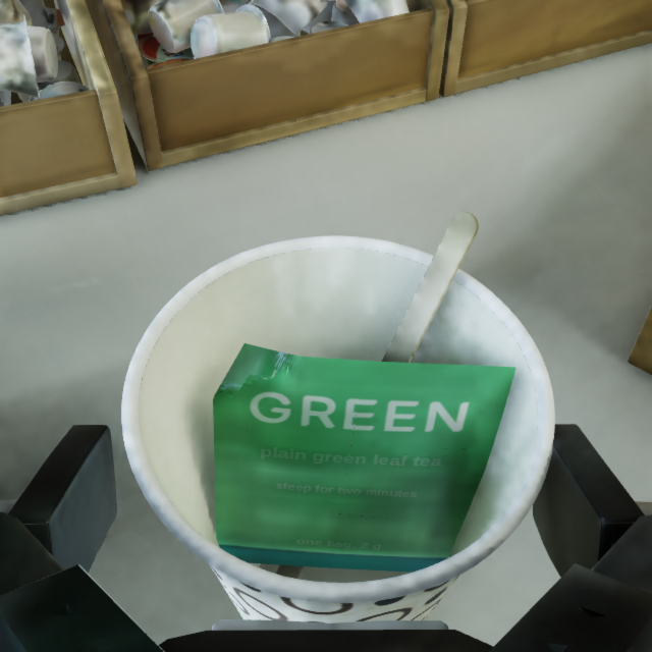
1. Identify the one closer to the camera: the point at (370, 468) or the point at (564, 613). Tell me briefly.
The point at (564, 613).
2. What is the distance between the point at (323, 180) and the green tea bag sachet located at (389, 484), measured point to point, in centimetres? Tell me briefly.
I'd say 22.9 centimeters.
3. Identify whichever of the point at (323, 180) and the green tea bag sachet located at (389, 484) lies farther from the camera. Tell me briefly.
The point at (323, 180).
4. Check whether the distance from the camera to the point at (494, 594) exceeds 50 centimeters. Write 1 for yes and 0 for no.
0
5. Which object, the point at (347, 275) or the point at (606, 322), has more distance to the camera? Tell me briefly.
The point at (606, 322) is deeper.
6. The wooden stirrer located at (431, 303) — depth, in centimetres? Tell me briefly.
That's 17.7 centimeters.
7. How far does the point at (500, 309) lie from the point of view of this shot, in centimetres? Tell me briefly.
The point at (500, 309) sits about 17.0 centimeters away.
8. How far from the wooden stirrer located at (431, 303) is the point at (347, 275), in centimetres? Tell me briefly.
About 2.4 centimeters apart.
